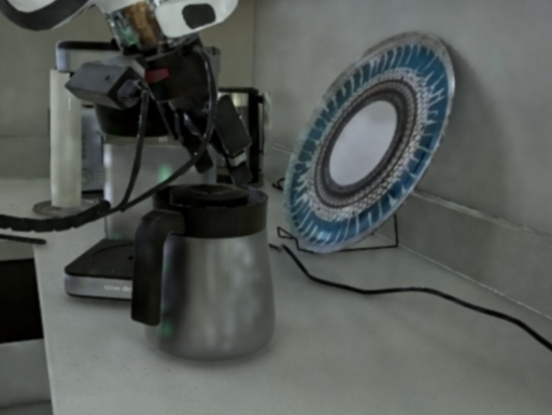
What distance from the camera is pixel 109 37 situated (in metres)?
1.733

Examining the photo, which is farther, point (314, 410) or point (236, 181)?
point (236, 181)

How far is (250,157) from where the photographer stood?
164.2cm

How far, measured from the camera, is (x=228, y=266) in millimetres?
687

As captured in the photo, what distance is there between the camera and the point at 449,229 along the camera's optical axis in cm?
106.4

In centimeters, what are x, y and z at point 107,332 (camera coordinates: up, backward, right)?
(-15.0, -77.0, -20.4)

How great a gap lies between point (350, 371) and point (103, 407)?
26.0cm

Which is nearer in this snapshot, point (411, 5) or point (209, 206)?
point (209, 206)

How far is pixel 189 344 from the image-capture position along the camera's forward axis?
0.692m

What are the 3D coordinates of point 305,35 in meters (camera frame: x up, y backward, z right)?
(0.418, -1.558, 0.070)

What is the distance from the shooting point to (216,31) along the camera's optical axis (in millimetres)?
1840

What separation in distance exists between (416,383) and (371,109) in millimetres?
617

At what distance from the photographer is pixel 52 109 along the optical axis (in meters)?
1.313

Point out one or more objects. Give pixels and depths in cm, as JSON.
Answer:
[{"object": "blue patterned round plate", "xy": [362, 128], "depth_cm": 117.5}, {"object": "steel jug", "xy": [208, 254], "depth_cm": 68.0}, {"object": "grey ring", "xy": [52, 210], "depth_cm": 135.0}]

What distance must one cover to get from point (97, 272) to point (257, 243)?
0.274 m

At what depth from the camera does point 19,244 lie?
114.5 cm

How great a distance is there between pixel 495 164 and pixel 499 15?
217 mm

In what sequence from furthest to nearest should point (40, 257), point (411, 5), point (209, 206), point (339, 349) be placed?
point (411, 5), point (40, 257), point (339, 349), point (209, 206)
